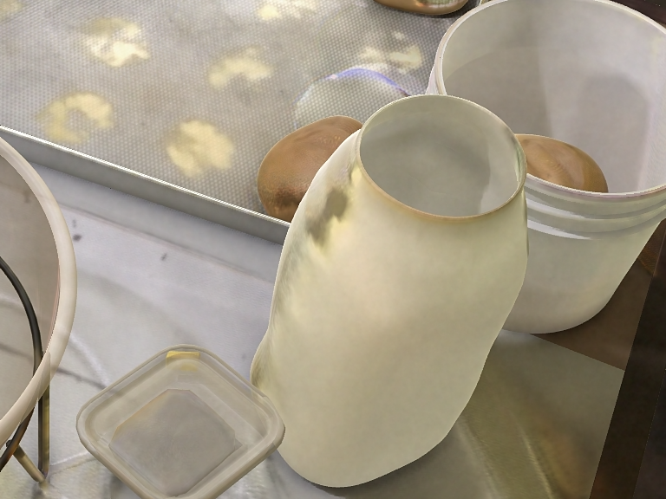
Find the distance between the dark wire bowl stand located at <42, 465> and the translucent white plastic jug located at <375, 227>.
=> ~32.0 centimeters.
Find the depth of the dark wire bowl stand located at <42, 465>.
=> ~92.7 centimeters.
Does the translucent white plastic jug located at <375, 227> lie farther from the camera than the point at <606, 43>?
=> No.
